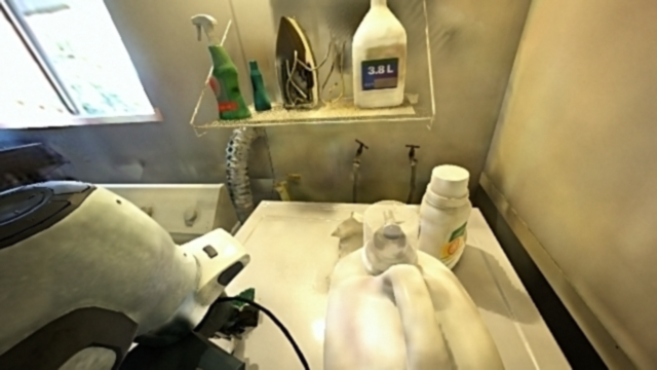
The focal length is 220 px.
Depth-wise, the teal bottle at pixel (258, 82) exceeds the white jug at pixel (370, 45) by 0.154 m.
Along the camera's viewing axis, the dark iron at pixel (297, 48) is 0.646 m out.
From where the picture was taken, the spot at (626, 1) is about 0.373 m away.
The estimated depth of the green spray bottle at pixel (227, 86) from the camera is 0.645 m.
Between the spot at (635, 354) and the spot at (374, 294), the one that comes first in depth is the spot at (374, 294).
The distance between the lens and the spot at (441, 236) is 0.417 m.
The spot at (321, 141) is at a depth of 0.953 m.
